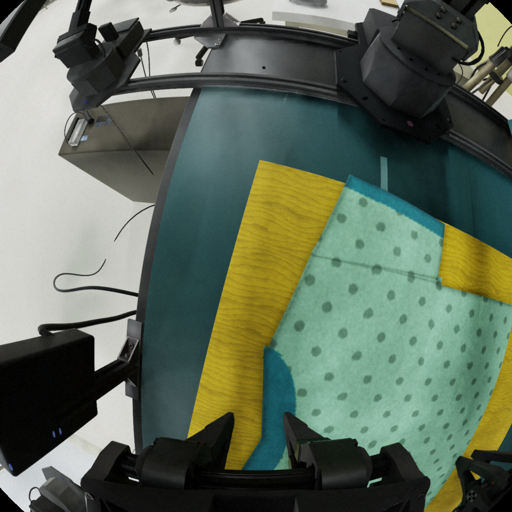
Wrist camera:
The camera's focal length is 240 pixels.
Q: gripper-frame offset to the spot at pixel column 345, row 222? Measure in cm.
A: Move 6.9 centimetres to the right, 15.7 centimetres up and 0.9 centimetres forward.
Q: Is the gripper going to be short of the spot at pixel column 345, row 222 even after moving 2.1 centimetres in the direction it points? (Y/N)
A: N.
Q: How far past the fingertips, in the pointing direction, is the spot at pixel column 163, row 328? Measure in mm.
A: Something like 117 millimetres.
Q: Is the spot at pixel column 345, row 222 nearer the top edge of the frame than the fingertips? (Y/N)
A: Y.
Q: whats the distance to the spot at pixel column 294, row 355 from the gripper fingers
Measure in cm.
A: roughly 6.1 centimetres
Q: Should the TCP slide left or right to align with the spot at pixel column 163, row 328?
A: The spot at pixel column 163, row 328? left.
